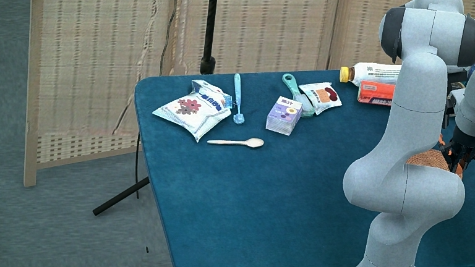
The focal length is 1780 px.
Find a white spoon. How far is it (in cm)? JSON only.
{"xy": [249, 143], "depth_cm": 433.0}
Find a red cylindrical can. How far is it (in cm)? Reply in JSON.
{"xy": [372, 94], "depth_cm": 445.5}
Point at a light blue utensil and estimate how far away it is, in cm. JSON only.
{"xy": [240, 117], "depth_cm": 438.1}
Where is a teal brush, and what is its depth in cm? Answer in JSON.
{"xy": [308, 107], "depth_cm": 442.4}
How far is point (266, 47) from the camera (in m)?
5.175
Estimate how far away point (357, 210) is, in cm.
419.0
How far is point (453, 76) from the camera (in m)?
4.171
